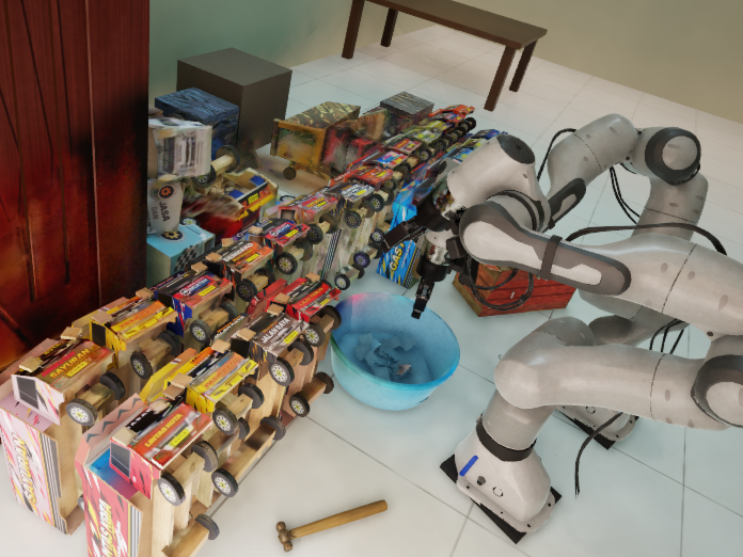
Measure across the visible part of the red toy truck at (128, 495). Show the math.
Real span: about 17.1 cm
Opposite edges: (84, 502), (198, 485)
Span in pixels = sqrt((198 - 84)^2 + (502 - 485)^2) = 115 px
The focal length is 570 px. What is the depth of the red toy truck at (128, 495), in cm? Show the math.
Distance = focal length * real span / span in pixels = 570 * 17.1 / 115 = 84.8 cm
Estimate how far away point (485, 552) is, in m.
1.09
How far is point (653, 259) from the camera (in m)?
0.79
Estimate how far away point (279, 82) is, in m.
2.26
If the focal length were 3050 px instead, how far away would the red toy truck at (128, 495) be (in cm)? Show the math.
Distance = focal length * real span / span in pixels = 3050 * 17.1 / 115 = 453.5 cm
